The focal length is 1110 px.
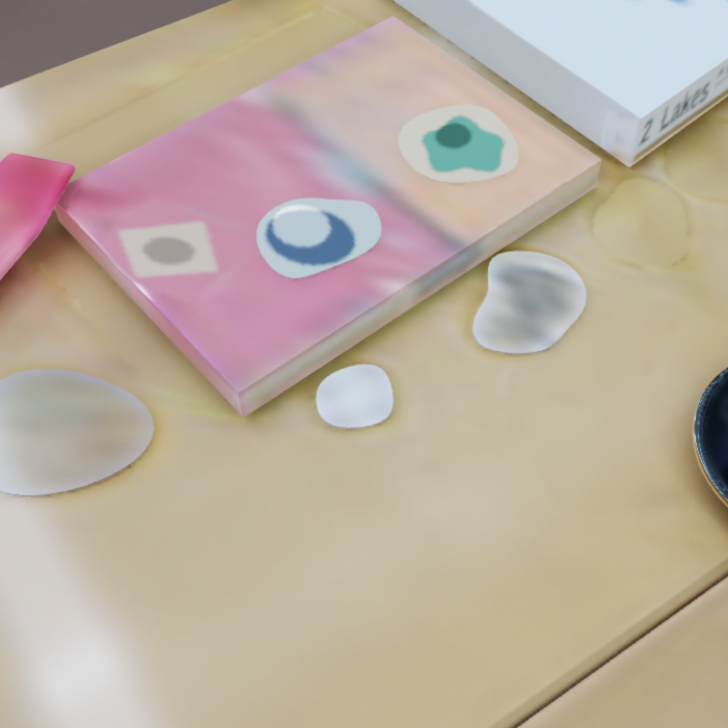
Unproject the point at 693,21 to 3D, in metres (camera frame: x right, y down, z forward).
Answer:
(0.188, -0.196, 0.617)

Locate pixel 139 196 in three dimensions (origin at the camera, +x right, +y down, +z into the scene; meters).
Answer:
(-0.114, -0.085, 0.566)

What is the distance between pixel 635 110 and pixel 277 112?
19.2 centimetres

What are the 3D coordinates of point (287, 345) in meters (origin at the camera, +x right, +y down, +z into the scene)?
(-0.035, -0.009, 0.511)

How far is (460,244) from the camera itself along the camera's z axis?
544mm

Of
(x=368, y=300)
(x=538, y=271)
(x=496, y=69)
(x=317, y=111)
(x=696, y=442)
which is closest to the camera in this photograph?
(x=696, y=442)

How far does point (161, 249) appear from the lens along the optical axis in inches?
21.47

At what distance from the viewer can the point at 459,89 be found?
0.609 metres

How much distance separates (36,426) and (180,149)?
6.57 inches

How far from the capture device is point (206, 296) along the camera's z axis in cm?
52.8

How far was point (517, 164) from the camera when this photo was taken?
0.575 metres

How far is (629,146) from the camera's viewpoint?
1.937 feet

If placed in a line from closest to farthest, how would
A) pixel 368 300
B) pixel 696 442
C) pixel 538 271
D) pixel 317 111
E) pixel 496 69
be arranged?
pixel 696 442, pixel 368 300, pixel 538 271, pixel 317 111, pixel 496 69

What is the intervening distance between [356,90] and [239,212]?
10.8 cm

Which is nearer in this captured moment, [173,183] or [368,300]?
[368,300]

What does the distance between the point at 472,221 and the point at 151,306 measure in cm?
16.3

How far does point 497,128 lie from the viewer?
59.0 centimetres

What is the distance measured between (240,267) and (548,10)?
243 mm

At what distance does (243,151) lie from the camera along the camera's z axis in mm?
584

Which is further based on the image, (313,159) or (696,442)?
(313,159)

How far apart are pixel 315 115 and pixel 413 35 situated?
3.44 inches

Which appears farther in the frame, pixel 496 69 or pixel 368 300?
pixel 496 69

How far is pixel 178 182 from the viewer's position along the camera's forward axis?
0.571m
